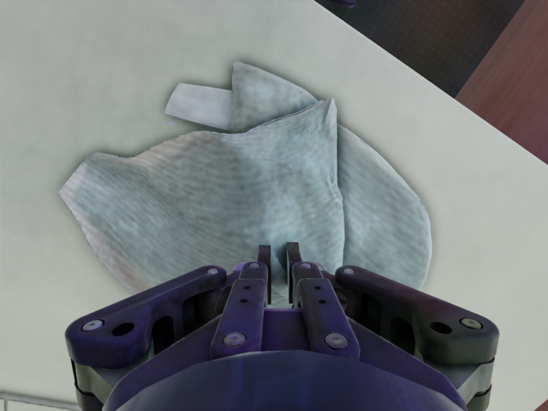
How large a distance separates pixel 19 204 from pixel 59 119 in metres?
0.075

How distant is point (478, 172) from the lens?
0.655 ft

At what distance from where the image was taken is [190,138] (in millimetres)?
166

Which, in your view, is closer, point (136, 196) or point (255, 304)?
point (255, 304)

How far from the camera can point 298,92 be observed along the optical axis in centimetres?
17.1

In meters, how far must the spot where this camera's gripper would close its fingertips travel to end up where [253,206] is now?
0.036

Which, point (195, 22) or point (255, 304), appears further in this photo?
point (195, 22)

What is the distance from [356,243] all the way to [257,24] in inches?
6.20

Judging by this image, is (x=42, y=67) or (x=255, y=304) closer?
(x=255, y=304)

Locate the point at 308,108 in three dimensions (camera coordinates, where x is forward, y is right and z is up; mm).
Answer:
(165, 21, 59)

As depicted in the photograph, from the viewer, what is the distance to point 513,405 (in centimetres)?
27.5

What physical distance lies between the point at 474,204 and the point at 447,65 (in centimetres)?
108.0

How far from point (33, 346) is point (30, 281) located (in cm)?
6.8

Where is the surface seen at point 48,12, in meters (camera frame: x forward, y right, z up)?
(0.166, -0.136, 0.117)

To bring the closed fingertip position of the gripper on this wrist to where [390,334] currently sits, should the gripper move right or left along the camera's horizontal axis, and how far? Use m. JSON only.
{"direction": "right", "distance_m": 0.041}

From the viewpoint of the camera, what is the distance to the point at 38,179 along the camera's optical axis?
19.7 centimetres

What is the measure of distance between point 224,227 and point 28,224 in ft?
0.519

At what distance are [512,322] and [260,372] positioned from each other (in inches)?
12.22

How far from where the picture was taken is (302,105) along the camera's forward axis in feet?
0.576

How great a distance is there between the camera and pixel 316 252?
180mm

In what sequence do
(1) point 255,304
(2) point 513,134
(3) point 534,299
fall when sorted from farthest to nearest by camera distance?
(2) point 513,134 > (3) point 534,299 > (1) point 255,304

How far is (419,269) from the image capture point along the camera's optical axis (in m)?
0.200

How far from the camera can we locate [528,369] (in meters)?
0.260

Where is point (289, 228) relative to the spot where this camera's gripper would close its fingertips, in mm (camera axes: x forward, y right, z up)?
(0, 7, 19)

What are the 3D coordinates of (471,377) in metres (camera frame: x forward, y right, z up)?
(0.074, 0.053, -0.046)

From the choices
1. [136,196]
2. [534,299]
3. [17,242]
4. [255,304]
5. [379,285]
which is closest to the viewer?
[255,304]

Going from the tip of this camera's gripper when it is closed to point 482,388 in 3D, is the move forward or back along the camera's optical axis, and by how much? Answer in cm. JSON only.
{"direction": "back", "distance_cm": 9.3}
